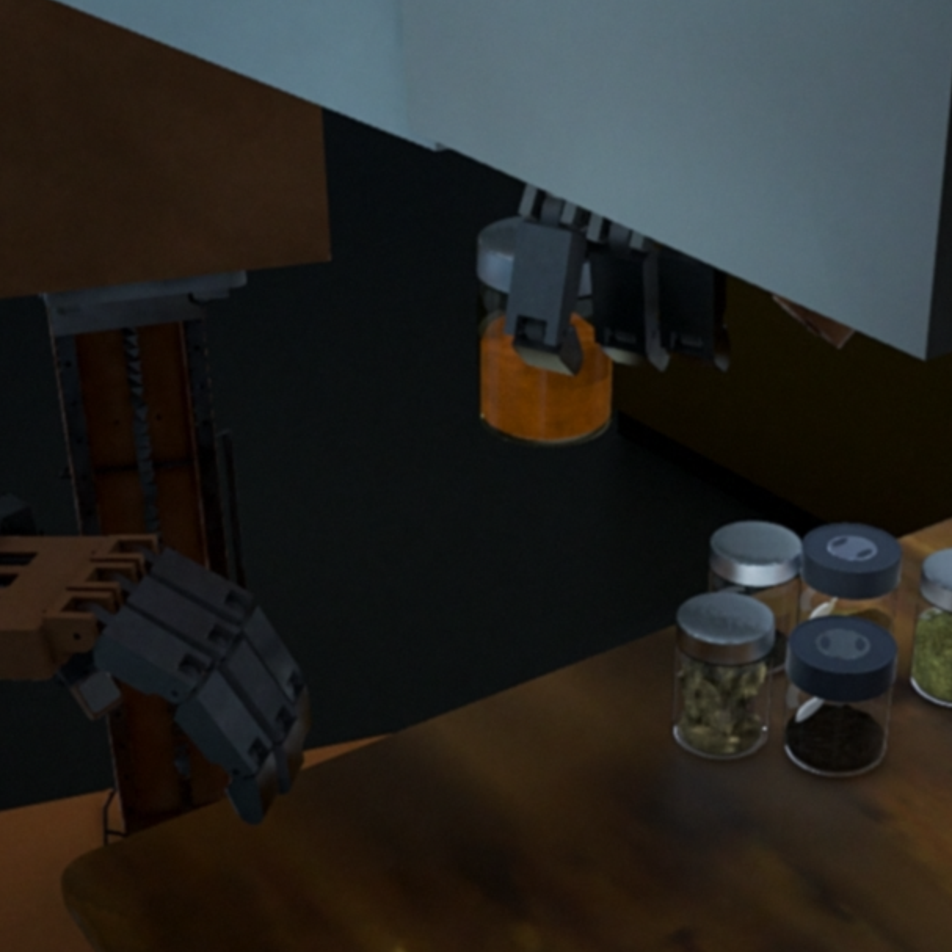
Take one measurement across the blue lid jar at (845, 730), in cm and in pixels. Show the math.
Real span ≈ 8.6 cm
Edge pixels: (783, 724), (887, 734)
Span in the image = √((887 − 783)² + (734 − 724)²) = 104 px
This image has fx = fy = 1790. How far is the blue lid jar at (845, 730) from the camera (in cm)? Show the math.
Depth = focal length × real span / span in the image = 1790 × 8.6 / 104 = 148.0 cm
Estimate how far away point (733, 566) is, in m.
1.55
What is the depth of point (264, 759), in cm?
111.6
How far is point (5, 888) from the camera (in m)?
1.95
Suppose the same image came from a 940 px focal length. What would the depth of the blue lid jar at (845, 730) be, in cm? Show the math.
Depth = focal length × real span / span in the image = 940 × 8.6 / 104 = 77.7 cm
